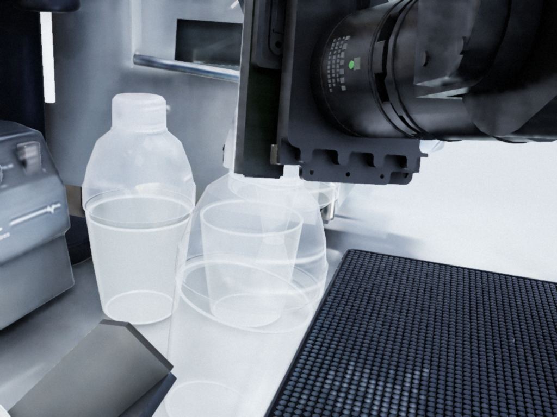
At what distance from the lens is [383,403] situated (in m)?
0.448

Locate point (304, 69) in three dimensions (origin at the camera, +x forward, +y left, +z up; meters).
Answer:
(0.276, -0.012, 0.061)

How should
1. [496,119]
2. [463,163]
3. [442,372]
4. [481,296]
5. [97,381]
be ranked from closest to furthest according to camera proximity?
[496,119], [97,381], [442,372], [481,296], [463,163]

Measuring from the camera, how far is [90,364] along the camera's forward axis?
201 mm

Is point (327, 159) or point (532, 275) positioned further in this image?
point (532, 275)

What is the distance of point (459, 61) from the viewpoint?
0.437ft

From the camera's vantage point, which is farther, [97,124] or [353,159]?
[97,124]

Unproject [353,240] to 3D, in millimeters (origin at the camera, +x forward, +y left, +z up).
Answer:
(768, -93, -40)

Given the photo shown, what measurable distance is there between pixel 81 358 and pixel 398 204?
759mm

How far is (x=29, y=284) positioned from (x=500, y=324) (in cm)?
41.7

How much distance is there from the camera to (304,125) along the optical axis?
27.9 cm

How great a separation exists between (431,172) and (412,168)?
2.706 ft

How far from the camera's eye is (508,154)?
1286mm

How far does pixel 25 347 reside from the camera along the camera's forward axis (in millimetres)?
500

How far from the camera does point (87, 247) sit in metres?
0.656

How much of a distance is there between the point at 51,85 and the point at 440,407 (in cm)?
45.8

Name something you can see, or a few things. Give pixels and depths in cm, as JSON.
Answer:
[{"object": "clear cup", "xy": [274, 261], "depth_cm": 34.7}]

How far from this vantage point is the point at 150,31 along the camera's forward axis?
692 mm
